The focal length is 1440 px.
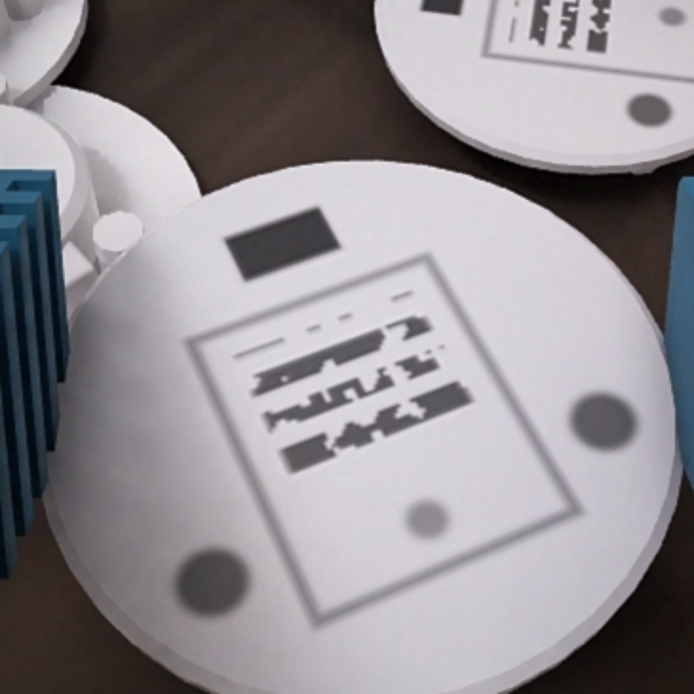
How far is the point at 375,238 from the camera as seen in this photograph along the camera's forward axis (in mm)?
93

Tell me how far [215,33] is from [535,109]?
0.038 m

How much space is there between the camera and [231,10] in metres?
0.150

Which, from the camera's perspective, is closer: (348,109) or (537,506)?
(537,506)

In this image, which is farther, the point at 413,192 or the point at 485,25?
the point at 485,25

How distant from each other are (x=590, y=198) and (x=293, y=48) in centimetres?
3.5

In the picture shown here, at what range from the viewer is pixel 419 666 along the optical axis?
0.077 metres

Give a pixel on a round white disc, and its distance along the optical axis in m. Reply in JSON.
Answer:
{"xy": [240, 489], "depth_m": 0.083}

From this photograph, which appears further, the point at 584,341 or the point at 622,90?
the point at 622,90

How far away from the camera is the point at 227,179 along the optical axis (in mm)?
138

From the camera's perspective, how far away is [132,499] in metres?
0.083

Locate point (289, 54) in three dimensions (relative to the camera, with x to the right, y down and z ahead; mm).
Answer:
(-6, -30, 147)

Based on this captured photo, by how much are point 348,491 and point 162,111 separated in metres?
0.070

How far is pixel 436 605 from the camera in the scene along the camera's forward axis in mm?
79

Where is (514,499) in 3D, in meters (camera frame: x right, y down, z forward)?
(0.010, 0.009, 0.083)

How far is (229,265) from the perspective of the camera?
0.303ft

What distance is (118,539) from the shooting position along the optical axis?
82 mm

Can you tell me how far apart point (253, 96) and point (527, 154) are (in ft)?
0.105
